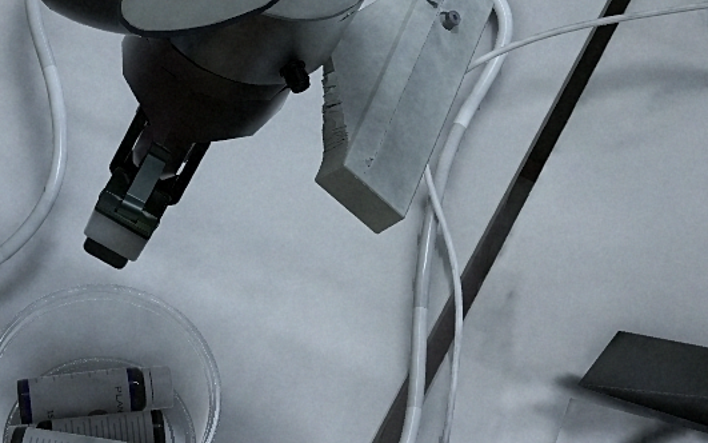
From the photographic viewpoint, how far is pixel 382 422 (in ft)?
4.292

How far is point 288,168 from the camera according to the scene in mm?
1364

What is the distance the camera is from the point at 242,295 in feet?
4.365

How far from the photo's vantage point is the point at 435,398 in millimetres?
1316

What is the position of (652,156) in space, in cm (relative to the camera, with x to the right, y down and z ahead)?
(16.4, -3.6, 138.8)

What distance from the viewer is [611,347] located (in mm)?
1317

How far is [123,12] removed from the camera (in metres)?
0.909

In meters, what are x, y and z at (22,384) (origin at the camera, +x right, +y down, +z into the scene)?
(-0.168, 0.083, 1.271)

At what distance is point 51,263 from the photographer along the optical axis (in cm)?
132.8

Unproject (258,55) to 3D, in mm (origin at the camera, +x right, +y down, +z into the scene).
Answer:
(-39, -67, 1009)

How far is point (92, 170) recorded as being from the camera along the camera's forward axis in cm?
135.3

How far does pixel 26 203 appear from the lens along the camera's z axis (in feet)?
4.401
